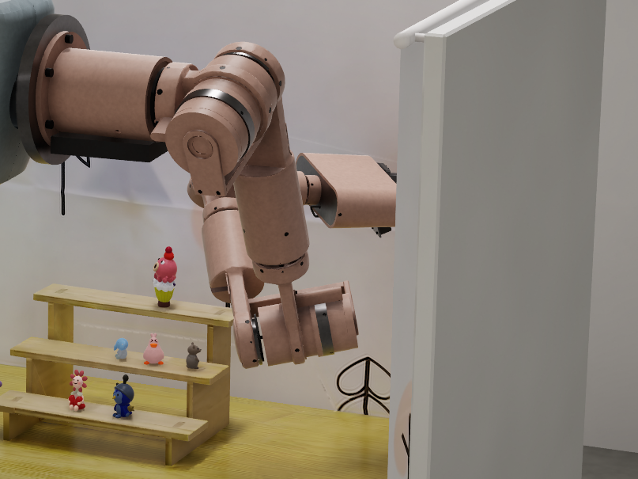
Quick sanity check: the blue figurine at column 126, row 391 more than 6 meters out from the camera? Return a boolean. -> false
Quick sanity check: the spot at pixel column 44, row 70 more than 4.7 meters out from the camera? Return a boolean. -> false
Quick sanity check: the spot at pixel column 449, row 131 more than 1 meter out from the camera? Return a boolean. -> true
